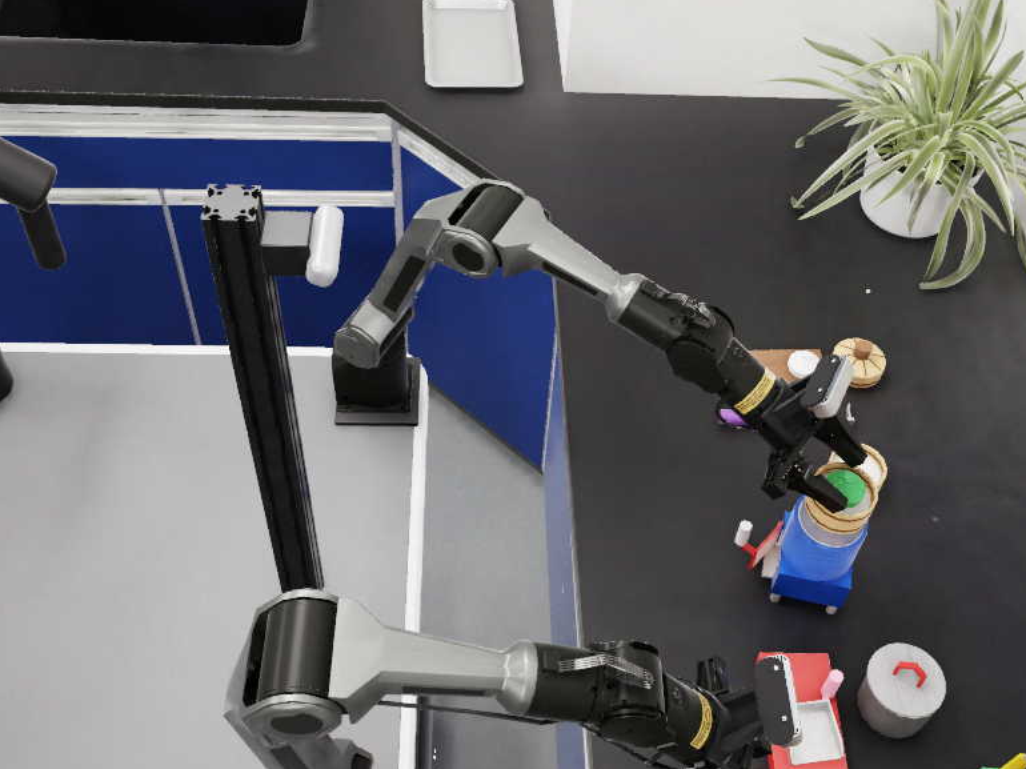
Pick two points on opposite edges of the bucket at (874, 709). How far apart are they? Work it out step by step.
Physical size: about 7.4 cm
Edges: (858, 696), (921, 727)
Size in the image = sqrt((921 - 858)^2 + (727 - 696)^2) = 70 px
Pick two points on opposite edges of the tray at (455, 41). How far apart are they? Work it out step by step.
Physical size: about 16.1 cm
Edges: (424, 41), (517, 41)
Size in the image = 517 - 424 = 93 px
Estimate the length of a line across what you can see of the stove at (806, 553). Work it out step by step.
Physical size: about 13.7 cm
Edges: (737, 533), (852, 567)
Size in the image = sqrt((852 - 737)^2 + (567 - 533)^2) = 120 px
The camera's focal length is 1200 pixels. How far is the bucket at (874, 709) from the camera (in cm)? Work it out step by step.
Depth = focal length * physical size / size in the image = 1200 * 7.4 / 70 = 126.9 cm
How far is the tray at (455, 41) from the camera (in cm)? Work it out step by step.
Depth = focal length * physical size / size in the image = 1200 * 16.1 / 93 = 207.7 cm
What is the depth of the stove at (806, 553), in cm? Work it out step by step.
Depth = focal length * physical size / size in the image = 1200 * 13.7 / 120 = 137.0 cm
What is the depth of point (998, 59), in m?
1.988
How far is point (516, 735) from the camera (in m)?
2.115
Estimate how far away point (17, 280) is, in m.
2.239
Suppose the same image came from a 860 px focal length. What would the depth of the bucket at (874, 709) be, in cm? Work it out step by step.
Depth = focal length * physical size / size in the image = 860 * 7.4 / 70 = 90.9 cm
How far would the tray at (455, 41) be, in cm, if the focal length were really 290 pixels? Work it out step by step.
Depth = focal length * physical size / size in the image = 290 * 16.1 / 93 = 50.2 cm
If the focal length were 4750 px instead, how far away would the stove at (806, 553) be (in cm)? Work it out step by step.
Depth = focal length * physical size / size in the image = 4750 * 13.7 / 120 = 542.3 cm
